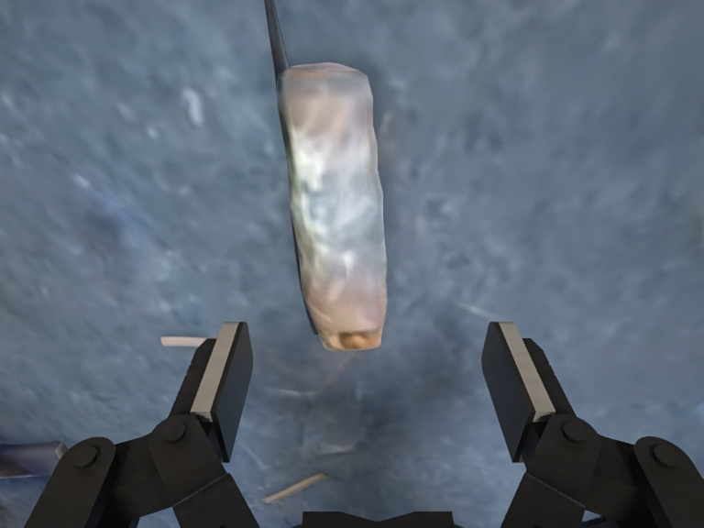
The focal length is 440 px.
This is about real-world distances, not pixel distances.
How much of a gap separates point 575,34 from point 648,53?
0.109 ft

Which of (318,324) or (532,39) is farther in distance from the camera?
(318,324)

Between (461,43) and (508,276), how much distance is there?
0.417 ft

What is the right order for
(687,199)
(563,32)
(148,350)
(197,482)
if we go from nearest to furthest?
1. (197,482)
2. (563,32)
3. (687,199)
4. (148,350)

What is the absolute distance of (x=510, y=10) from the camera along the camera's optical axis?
175 mm

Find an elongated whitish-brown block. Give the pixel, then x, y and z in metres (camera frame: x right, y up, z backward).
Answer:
[316, 121], at (-0.015, 0.061, -0.191)

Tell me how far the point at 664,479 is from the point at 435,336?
0.594 feet

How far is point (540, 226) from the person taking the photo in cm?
23.3

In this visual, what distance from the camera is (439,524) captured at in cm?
9.0

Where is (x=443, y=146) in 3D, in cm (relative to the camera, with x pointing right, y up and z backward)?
(4.3, 5.5, -20.9)

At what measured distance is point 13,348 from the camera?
0.287m

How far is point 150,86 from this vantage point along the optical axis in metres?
0.197

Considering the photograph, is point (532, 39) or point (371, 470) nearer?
point (532, 39)

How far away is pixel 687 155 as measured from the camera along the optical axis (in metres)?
0.209

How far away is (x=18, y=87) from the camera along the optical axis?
20.0cm

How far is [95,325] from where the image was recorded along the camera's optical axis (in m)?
0.275

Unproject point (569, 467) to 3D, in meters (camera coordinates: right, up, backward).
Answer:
(0.048, -0.045, -0.098)

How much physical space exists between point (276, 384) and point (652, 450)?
237 millimetres
